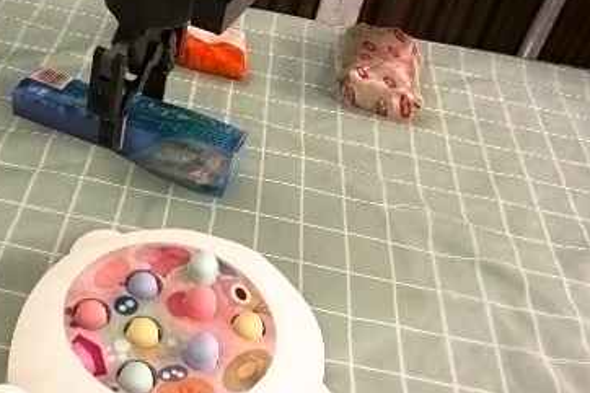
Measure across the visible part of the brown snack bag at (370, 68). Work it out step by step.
Actual span ≈ 8.9 cm
Edge pixels: (337, 64), (418, 76)
Span in the image = √((418 - 337)² + (76 - 64)²) = 82 px
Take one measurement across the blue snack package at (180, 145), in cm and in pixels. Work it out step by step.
Actual span ≈ 6.7 cm
Edge pixels: (168, 180), (194, 111)
Span in the image = √((194 - 168)² + (180 - 111)²) = 74 px
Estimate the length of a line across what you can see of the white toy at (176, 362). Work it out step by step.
Actual span ≈ 20.9 cm
Edge pixels: (8, 380), (322, 347)
Span in the image = √((322 - 8)² + (380 - 347)²) = 316 px
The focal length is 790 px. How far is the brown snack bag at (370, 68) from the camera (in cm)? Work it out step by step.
Distance from the camera = focal length × actual span / span in the image = 790 × 8.9 / 82 = 85.7 cm
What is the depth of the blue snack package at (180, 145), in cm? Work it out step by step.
Distance from the camera = focal length × actual span / span in the image = 790 × 6.7 / 74 = 71.5 cm
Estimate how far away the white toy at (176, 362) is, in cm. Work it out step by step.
Distance from the camera = focal length × actual span / span in the image = 790 × 20.9 / 316 = 52.2 cm
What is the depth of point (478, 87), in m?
0.923
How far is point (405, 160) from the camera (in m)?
0.789
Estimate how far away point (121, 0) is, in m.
0.613
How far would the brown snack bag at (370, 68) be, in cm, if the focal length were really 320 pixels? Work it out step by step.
Distance from the camera = focal length × actual span / span in the image = 320 × 8.9 / 82 = 34.7 cm
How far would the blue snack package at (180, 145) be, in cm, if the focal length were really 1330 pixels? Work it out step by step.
Distance from the camera = focal length × actual span / span in the image = 1330 × 6.7 / 74 = 120.4 cm
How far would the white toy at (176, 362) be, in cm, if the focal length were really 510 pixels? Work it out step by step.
Distance from the camera = focal length × actual span / span in the image = 510 × 20.9 / 316 = 33.7 cm
